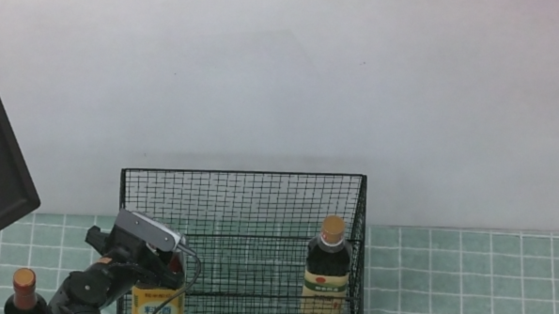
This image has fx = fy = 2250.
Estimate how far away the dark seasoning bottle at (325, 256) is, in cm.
320.0
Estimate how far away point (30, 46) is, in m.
3.139
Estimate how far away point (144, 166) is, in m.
3.373
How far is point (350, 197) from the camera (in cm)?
343.3
